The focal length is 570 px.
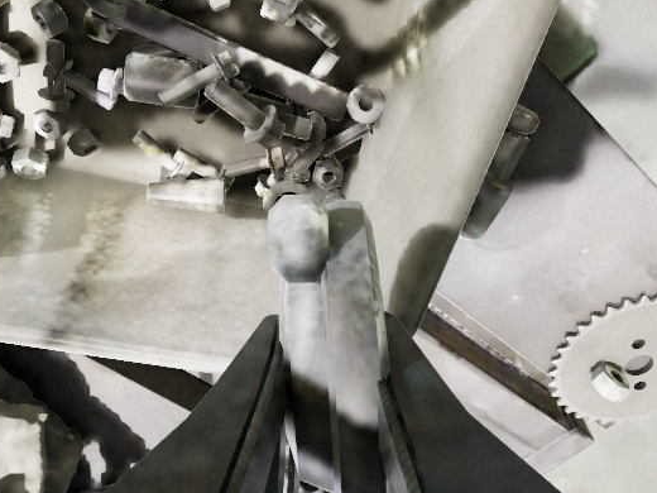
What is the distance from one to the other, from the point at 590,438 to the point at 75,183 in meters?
0.233

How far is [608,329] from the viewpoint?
0.213 metres

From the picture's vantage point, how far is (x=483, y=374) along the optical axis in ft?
0.753

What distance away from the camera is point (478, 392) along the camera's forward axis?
23.5 cm

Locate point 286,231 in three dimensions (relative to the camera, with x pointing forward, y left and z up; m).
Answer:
(0.078, 0.006, 0.002)

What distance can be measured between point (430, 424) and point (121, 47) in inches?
5.21

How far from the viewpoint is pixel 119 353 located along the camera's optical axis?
13.4 cm

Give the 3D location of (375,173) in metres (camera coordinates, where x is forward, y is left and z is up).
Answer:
(0.151, -0.013, 0.020)

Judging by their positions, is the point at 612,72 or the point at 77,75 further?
the point at 612,72

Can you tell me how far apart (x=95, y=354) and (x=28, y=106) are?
76mm

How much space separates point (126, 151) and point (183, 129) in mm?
19

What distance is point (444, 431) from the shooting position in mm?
63

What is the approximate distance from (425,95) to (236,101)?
0.046m

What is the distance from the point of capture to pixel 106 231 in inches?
6.13

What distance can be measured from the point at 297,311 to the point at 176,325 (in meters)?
0.067

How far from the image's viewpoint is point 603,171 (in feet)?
0.587

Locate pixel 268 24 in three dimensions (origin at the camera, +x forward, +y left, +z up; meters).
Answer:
(0.149, 0.016, 0.060)

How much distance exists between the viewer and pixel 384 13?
148 millimetres

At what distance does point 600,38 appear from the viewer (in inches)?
18.63
